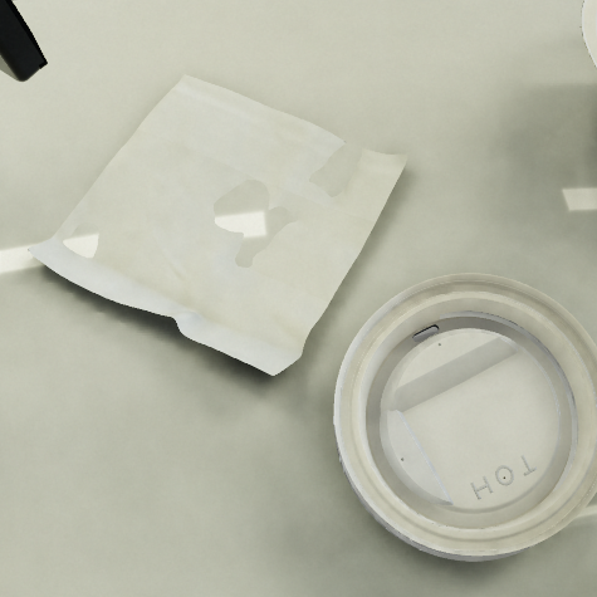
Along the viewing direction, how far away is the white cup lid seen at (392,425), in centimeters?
The camera is 20.0 cm from the white cup lid seen at (392,425).
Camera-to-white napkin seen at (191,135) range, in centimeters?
Roughly 27.0 cm.
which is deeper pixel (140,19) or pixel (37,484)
pixel (140,19)
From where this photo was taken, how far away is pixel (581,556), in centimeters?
The depth is 19.3 cm.
